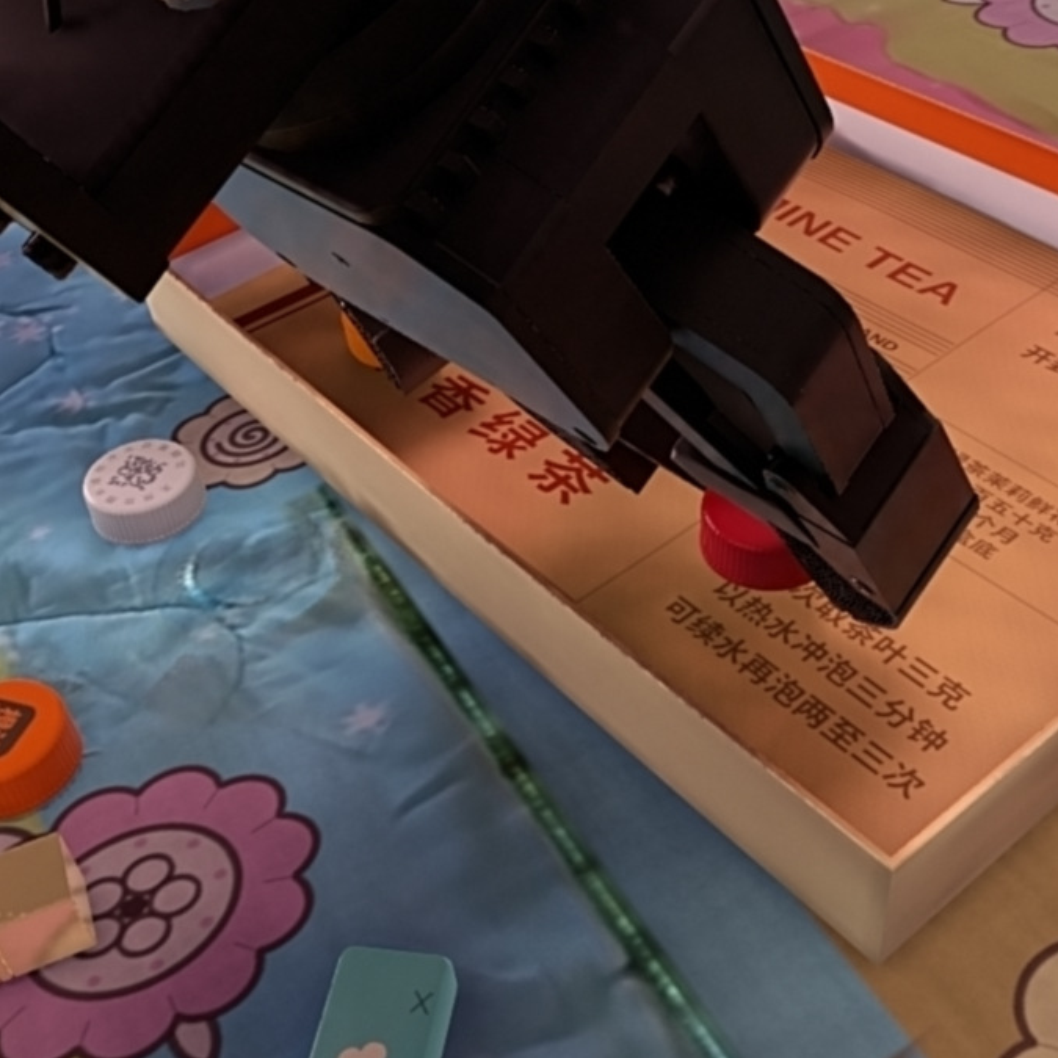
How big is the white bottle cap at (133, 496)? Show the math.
Physical size ≈ 3.0 cm
Endpoints: (89, 511), (200, 474)
Apparent size = √((200 − 89)² + (511 − 474)²) = 117 px
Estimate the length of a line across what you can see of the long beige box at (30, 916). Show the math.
Physical size ≈ 2.4 cm
Endpoints: (6, 851), (48, 963)
Apparent size = √((48 − 6)² + (963 − 851)²) = 120 px
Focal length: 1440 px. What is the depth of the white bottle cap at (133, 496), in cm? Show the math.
Depth = focal length × physical size / apparent size = 1440 × 3.0 / 117 = 36.9 cm
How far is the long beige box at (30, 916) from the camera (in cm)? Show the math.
Depth = focal length × physical size / apparent size = 1440 × 2.4 / 120 = 28.8 cm
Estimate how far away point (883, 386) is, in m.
0.21
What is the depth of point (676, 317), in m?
0.19
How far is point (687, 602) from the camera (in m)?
0.35
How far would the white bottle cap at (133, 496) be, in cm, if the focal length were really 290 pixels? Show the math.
Depth = focal length × physical size / apparent size = 290 × 3.0 / 117 = 7.4 cm
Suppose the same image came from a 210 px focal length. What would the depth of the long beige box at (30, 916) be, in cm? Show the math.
Depth = focal length × physical size / apparent size = 210 × 2.4 / 120 = 4.2 cm
